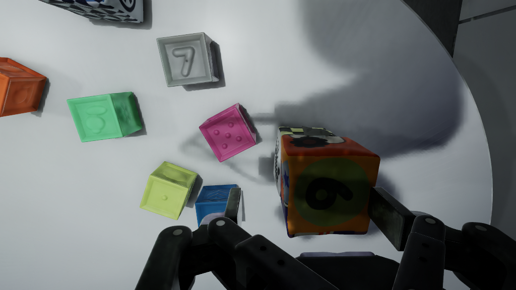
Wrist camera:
Q: Quick check: fingertips to the orange purple patterned cube @ [312, 182], along the approach axis, how far in centimeters? Answer in JSON.
A: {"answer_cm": 2.8}
Q: What's the move from fingertips to the grey cube @ [193, 64], per gripper axis in centimeters? Answer in JSON. Count right and down and forward as positive.
A: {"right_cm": -10.4, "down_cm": -9.4, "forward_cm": 13.5}
Q: Compute the displacement from the fingertips to the yellow green cube @ [170, 201] in the end-effector frame. (Unit: centimeters) Answer in JSON. Use signs: + is right and down and forward.
A: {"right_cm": -14.9, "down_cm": 8.4, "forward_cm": 13.5}
Q: fingertips to the green cube @ [120, 111] under 40 centimetres? Answer in JSON.
A: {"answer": true}
Q: Sideways move to line up with the orange purple patterned cube @ [312, 182], please. (Unit: centimeters) Answer in JSON. Use signs: + is right.
A: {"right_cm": 1.5}
Q: Must the jaws be moved left so they line up with the spot at [418, 57]? Answer in JSON.
A: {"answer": false}
